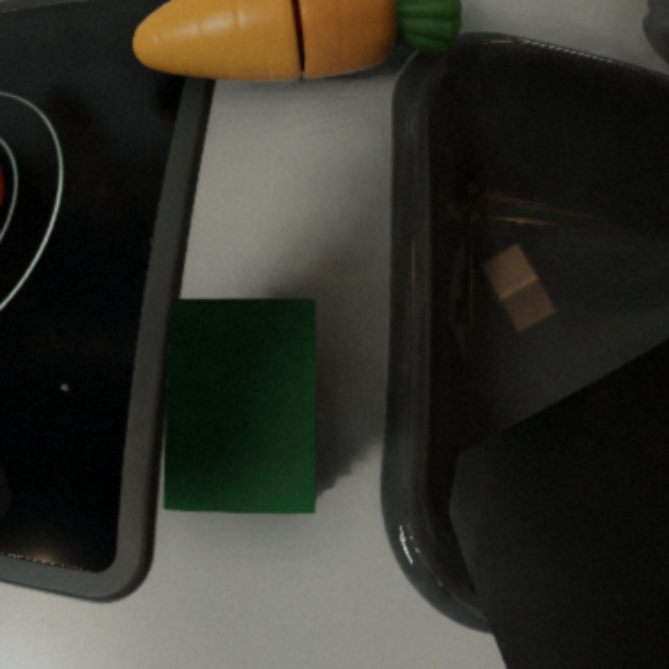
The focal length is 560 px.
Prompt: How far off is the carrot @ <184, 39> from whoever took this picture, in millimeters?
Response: 128 millimeters

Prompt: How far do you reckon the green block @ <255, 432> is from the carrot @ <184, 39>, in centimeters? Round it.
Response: 10 centimeters

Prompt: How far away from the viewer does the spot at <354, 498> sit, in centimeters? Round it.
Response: 13 centimeters

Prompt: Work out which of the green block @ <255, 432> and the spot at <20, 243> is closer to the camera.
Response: the green block @ <255, 432>

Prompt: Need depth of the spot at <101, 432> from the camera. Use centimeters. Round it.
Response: 12 centimeters

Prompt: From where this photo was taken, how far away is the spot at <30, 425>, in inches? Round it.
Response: 5 inches

